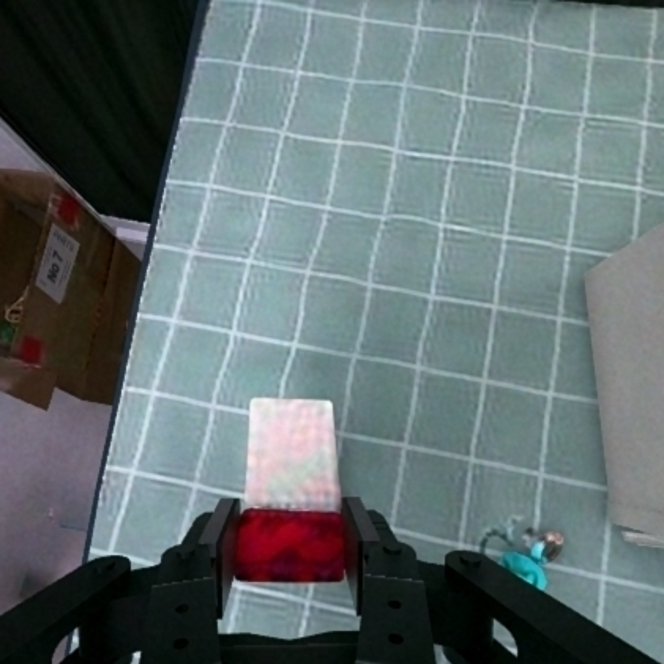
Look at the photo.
Work out how much the end effector should move sideways and vertically to point at the small teal trinket. Round it. Reply in plain English. -> Slide 12 centimetres right and 4 centimetres down.
How far forward along the tool axis does the small teal trinket sit relative to the gripper's fingertips? Round it. Reply in plain English. -> 5 centimetres.
